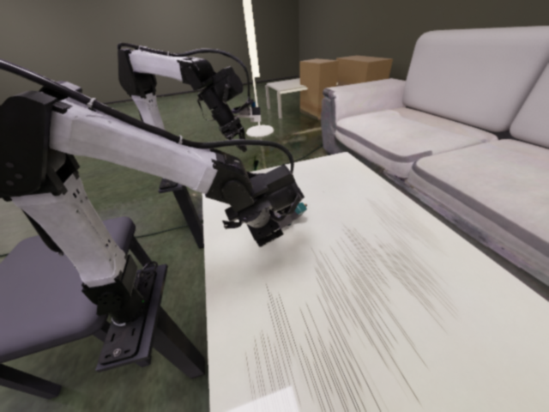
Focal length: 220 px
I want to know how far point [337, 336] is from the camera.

16.9 inches

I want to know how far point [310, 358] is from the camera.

15.9 inches

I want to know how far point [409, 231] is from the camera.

24.6 inches

